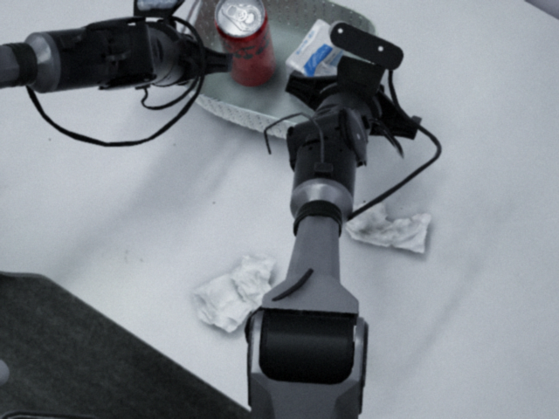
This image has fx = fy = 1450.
| the white crumpled tissue located at (408, 239) depth value (metres) | 1.60 |
| the surface at (3, 75) depth from viewpoint (metres) | 1.30 |
| depth reading for the surface at (470, 188) (metres) | 1.62 |
| the surface at (15, 303) depth value (metres) | 2.40 |
| the surface at (464, 339) depth from viewpoint (metres) | 1.58 |
